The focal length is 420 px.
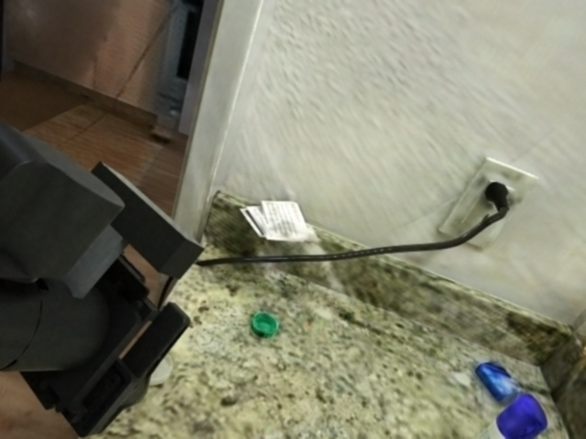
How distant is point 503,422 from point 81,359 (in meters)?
0.383

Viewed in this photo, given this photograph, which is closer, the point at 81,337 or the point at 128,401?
the point at 81,337

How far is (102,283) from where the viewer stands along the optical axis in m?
0.289

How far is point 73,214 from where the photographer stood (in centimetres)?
19.8

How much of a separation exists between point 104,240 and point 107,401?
0.363ft

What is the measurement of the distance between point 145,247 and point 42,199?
0.233 ft

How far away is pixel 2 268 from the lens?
0.608 feet

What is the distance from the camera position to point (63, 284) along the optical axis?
25.6 cm

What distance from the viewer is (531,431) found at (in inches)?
15.46

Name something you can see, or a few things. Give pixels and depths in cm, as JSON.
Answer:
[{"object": "black power cord", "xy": [494, 190], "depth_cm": 51.2}]

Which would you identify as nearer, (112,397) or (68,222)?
(68,222)

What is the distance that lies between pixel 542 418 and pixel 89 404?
0.391 metres

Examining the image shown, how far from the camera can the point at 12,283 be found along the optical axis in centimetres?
21.7

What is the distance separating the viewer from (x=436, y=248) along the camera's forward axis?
483 mm

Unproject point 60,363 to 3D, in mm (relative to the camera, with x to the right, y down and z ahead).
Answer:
(-140, 87, 255)

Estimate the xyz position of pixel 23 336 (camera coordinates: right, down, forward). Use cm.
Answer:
(-13.9, 6.0, 21.8)

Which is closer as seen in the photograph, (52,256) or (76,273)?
(52,256)

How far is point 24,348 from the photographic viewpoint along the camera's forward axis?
0.223 meters
